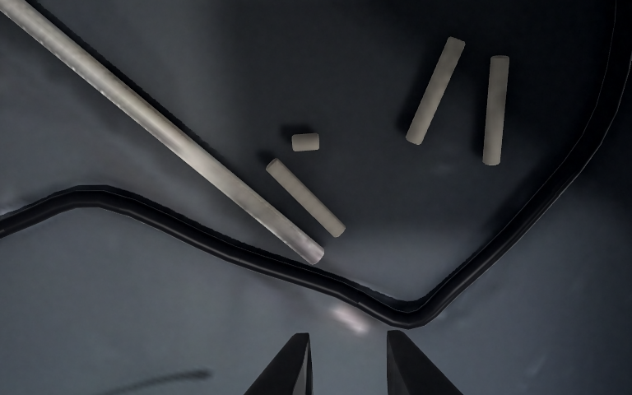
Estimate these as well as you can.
* **the long stick seen at (250,197) offset from gripper (L/R):** left: 2.6 centimeters
* **the off-white stick seen at (445,72) left-right offset from the fingertips:** right: 2.4 centimeters
* **TCP correction for the black glue gun cord seen at (603,121):** right: 6.5 centimeters / up: 3.5 centimeters
* **left or right from the jaws to the spot at pixel (29,20):** left
